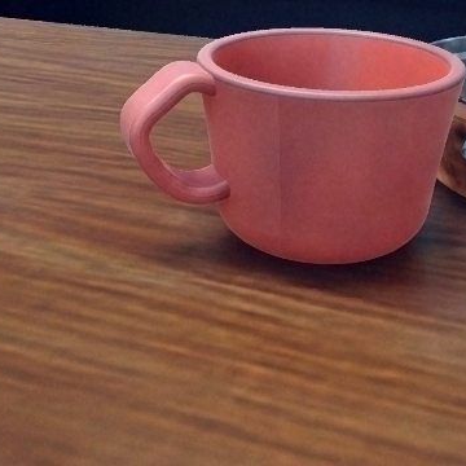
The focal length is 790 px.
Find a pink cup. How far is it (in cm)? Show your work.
Position in the image: (328, 166)
Opposite edges: (137, 90), (437, 173)
Size in the image = sqrt((437 - 137)^2 + (173 - 90)^2) = 311 px
True size ≈ 6.6 cm
Depth = focal length * true size / size in the image = 790 * 6.6 / 311 = 16.8 cm
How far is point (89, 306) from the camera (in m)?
0.161
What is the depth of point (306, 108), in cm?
15.3
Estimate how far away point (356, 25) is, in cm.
53.4
